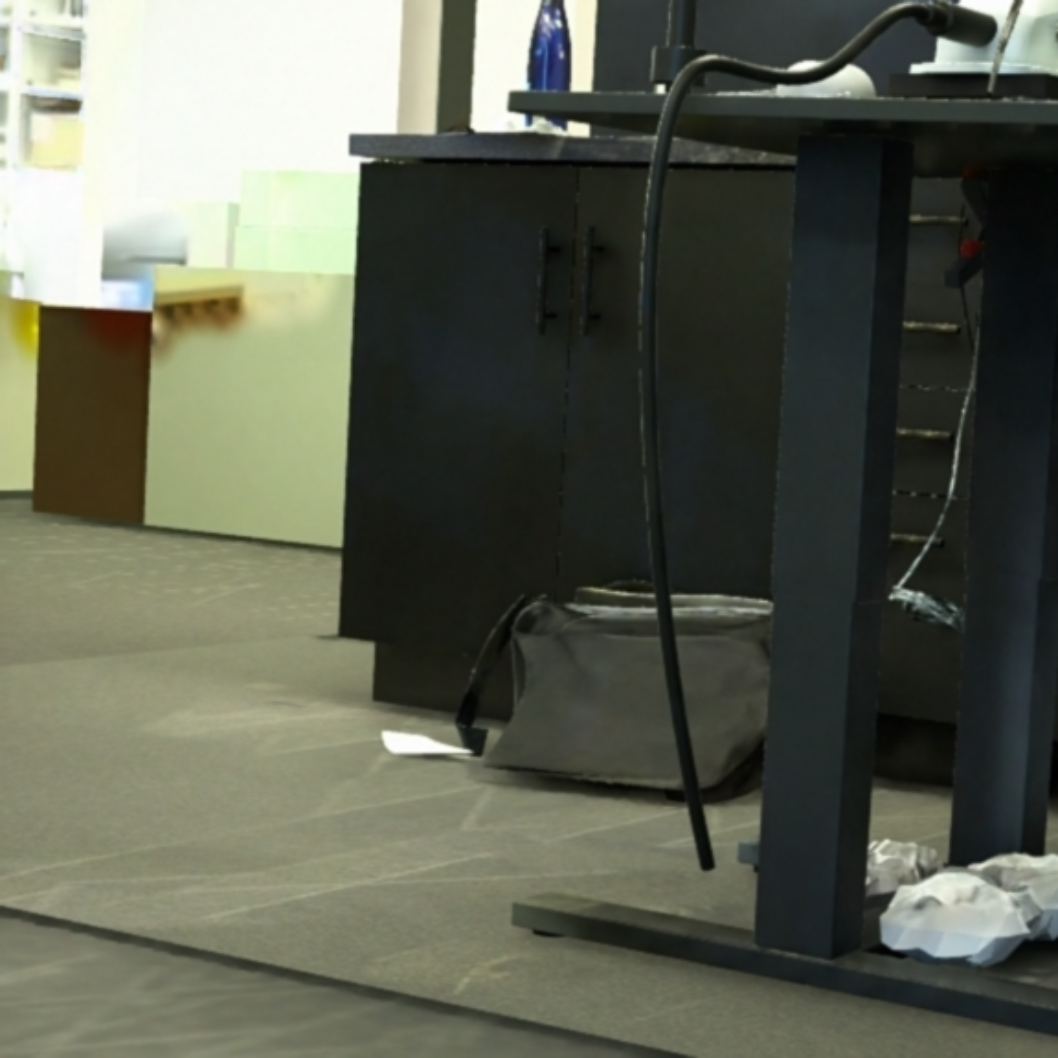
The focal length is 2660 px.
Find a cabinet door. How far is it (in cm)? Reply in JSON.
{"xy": [416, 540], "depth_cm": 399.0}
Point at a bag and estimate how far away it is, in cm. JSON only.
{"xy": [618, 695], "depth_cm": 350.8}
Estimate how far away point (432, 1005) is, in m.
2.34
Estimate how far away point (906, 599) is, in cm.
291.7
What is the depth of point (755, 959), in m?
2.45
